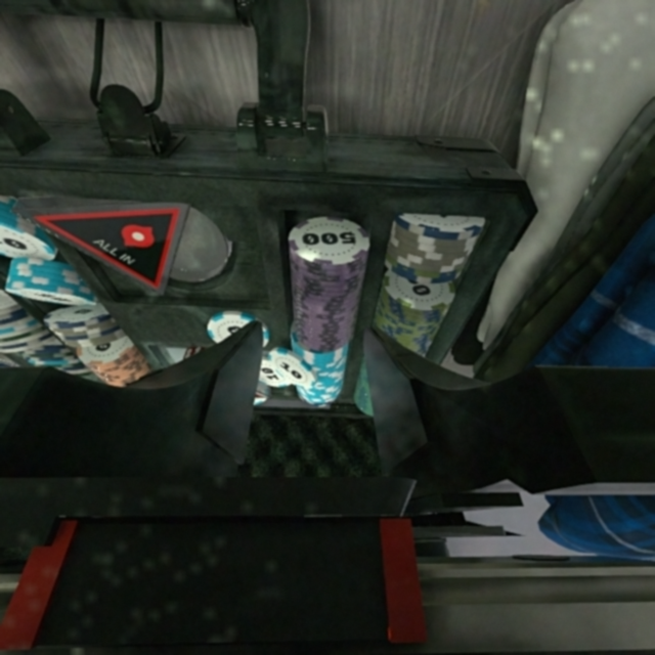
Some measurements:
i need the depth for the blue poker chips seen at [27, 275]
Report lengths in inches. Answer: 6.1 in
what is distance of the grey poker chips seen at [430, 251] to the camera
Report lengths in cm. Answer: 12.4 cm
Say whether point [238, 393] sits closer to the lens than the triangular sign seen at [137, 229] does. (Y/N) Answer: Y
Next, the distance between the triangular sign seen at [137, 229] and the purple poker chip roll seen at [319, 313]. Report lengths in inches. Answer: 3.7 in
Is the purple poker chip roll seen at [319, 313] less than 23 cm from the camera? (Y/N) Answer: Y
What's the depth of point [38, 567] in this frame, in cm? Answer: 2.3 cm
